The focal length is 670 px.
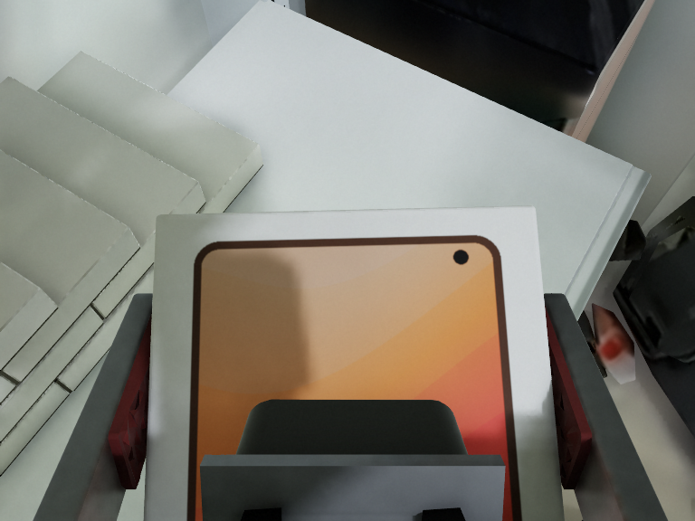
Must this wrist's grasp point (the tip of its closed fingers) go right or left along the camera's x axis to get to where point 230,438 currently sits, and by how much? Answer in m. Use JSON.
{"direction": "left", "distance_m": 0.024}

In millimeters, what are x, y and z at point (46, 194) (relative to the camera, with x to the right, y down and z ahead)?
(-185, -41, 409)

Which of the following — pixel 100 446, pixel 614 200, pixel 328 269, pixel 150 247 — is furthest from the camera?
pixel 614 200

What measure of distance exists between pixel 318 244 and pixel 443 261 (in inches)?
1.04

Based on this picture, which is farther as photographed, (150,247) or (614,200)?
(614,200)

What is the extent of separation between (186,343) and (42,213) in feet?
1.016

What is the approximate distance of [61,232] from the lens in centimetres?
39.6

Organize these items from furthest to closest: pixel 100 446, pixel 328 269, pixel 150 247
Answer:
pixel 150 247, pixel 328 269, pixel 100 446

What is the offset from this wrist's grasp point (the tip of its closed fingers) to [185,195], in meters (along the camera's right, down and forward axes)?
(-0.107, -0.058, 0.281)

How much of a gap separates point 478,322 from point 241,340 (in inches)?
1.92

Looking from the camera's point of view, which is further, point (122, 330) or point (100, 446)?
point (122, 330)

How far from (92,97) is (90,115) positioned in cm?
1.8

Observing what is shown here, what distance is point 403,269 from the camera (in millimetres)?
139

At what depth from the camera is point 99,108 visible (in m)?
0.506

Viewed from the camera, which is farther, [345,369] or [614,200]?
[614,200]

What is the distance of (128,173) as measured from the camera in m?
0.447

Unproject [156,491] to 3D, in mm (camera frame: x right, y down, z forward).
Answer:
(-37, 45, 129)

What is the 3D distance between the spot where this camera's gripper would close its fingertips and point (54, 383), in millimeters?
314

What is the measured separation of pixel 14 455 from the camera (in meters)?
0.407

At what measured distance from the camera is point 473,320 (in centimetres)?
13.7

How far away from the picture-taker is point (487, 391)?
0.133 m

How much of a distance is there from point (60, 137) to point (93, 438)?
1.287 feet

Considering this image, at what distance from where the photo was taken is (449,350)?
0.135 m

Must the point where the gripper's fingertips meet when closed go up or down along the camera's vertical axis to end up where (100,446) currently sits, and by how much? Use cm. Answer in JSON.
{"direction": "down", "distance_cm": 1.8}

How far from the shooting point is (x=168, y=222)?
141 mm

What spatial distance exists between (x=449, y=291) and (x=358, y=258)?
20mm

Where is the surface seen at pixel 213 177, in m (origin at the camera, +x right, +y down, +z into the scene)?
(-0.096, -0.059, 0.475)
